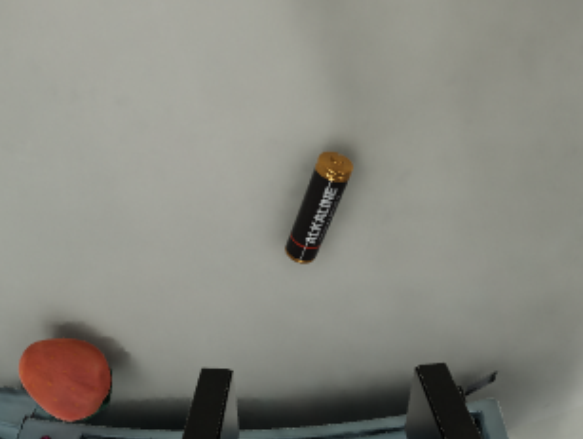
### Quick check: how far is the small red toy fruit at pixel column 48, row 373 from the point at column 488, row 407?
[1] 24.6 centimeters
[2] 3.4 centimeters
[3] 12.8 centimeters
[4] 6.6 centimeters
1

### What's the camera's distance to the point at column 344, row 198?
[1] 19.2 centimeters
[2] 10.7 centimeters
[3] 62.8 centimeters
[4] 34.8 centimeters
1

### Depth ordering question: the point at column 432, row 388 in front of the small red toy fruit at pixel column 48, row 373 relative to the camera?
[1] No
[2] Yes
2

